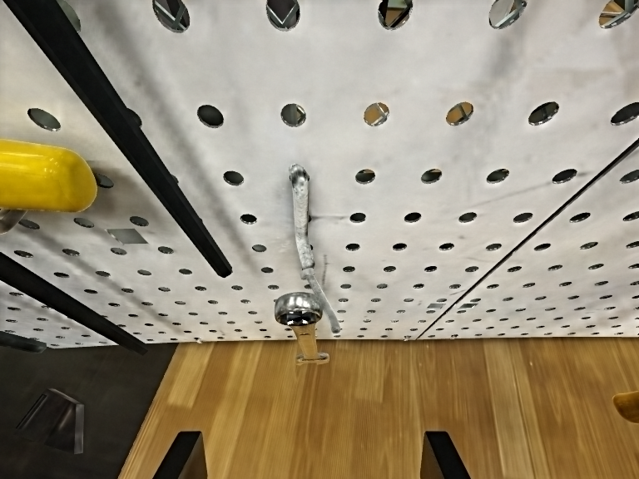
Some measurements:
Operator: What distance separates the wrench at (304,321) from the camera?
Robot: 121mm
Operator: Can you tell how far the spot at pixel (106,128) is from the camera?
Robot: 62mm
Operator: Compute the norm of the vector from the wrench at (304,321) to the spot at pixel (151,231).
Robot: 86mm
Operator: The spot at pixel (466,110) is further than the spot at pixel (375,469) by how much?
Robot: 305mm
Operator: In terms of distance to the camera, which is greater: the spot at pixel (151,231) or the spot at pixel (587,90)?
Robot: the spot at pixel (151,231)
